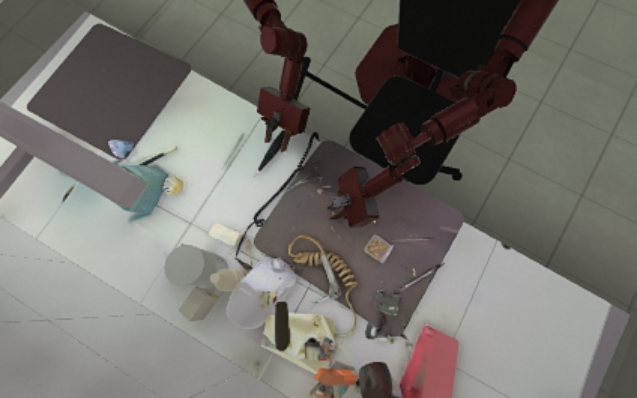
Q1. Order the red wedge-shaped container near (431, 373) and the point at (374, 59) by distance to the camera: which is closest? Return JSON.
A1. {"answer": "red wedge-shaped container near (431, 373)"}

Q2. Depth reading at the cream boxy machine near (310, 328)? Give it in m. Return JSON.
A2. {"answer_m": 0.80}

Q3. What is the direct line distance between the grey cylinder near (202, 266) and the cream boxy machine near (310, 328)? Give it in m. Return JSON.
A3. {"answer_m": 0.30}

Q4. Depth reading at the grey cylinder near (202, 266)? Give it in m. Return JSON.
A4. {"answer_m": 0.82}

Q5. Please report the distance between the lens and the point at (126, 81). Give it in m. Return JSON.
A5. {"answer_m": 1.22}

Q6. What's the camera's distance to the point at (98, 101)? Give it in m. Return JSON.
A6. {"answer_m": 1.22}

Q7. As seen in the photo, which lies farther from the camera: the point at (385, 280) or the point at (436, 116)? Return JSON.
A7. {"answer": "point at (385, 280)"}

